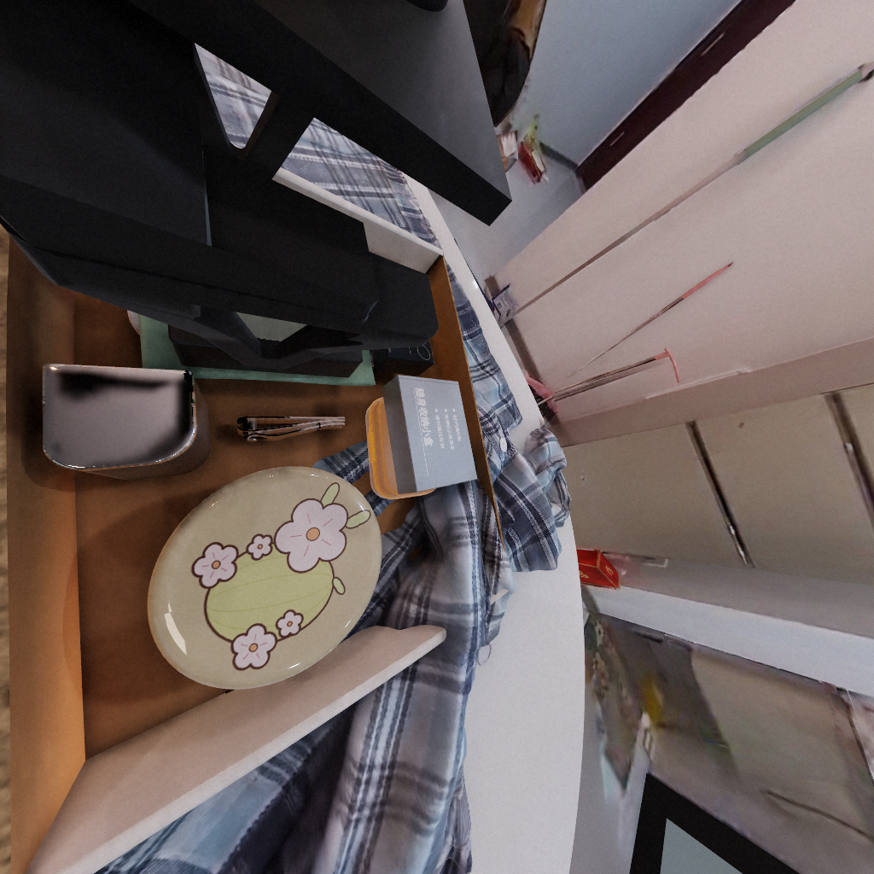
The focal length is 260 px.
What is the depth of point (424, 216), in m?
0.260
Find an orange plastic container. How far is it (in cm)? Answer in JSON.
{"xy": [380, 475], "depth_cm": 15.0}
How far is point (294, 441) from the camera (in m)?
0.148
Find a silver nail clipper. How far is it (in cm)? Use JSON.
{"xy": [324, 423], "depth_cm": 15.0}
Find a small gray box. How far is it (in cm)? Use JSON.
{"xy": [412, 402], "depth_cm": 14.7}
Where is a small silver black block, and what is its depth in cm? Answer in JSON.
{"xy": [98, 424], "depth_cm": 7.8}
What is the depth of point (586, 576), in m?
1.330
